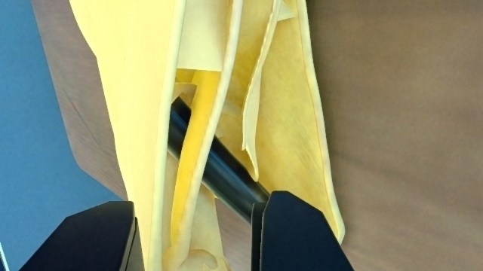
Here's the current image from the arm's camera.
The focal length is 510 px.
[request] whats the distance to the spot at pixel 383,265 from the gripper fingers
[reply] 2.3in in a straight line.
[request] Within 0.86in, is the end effector aimed at the spot at pixel 447,229? Write 1 for yes and 0 for no.
[reply] 0
[request] Does the spot at pixel 402,44 lie left or right of the jaws?
[reply] Right.
[request] please estimate depth for the spot at pixel 447,229
[reply] Around 4.2in.
[request] From the tips of the fingers, how far forward along the approach axis is the spot at pixel 402,44?
[reply] Looks like 1.1in.
